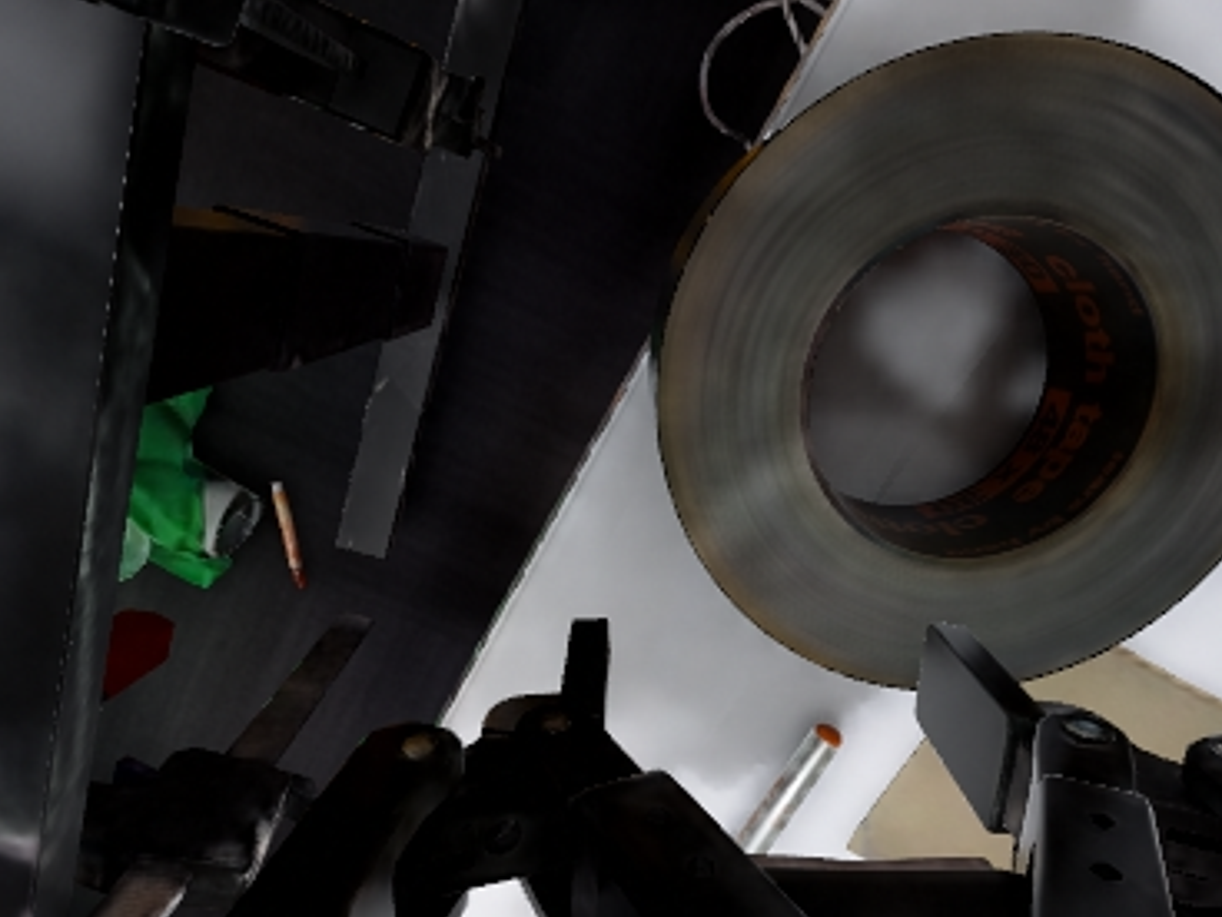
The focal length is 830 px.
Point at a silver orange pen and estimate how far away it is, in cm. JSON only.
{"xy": [818, 755], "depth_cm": 25.7}
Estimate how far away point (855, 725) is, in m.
0.266
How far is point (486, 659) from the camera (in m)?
0.257
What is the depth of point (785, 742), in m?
0.267
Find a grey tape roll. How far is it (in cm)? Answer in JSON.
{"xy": [1031, 121], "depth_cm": 16.9}
